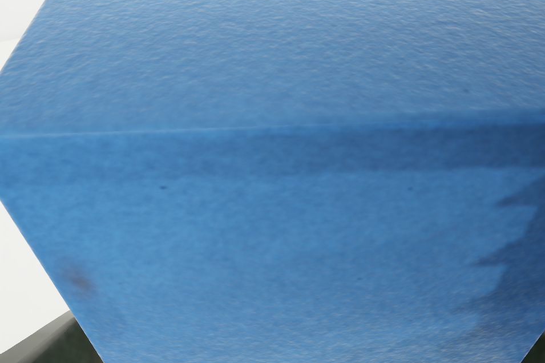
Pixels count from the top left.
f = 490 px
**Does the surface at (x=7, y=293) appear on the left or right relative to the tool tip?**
Left.

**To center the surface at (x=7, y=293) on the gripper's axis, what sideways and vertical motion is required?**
11.1cm to the left, 3.3cm down.

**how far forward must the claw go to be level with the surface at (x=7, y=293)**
Around 8.0cm.

